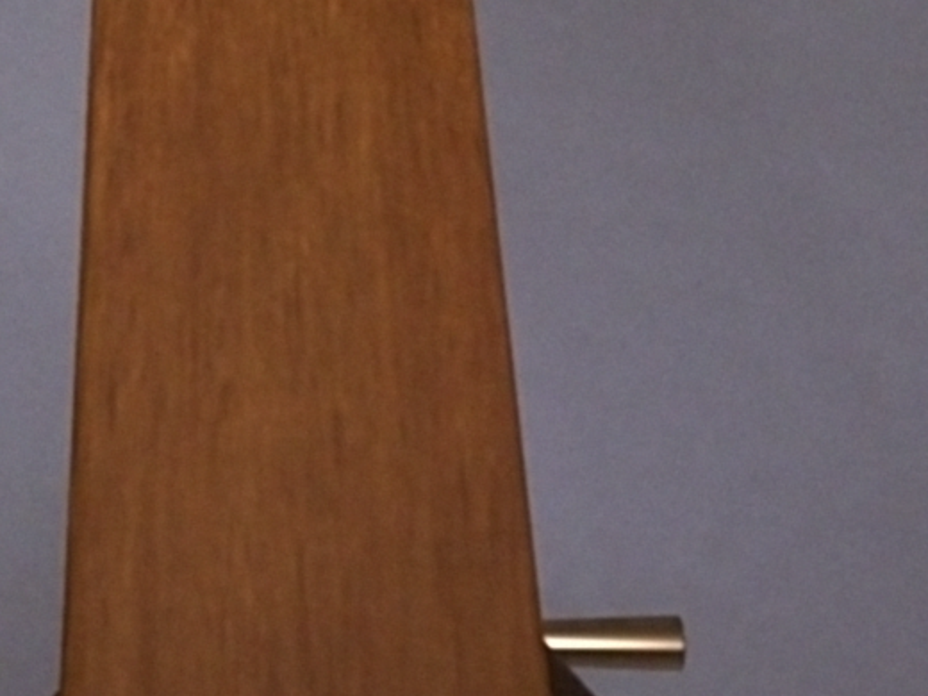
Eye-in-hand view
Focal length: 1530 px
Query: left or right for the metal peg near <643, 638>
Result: Right.
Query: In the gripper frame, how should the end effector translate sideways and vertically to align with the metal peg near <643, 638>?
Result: Right by 0.047 m; down by 0.064 m.
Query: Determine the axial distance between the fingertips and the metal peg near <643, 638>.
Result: 0.074 m.
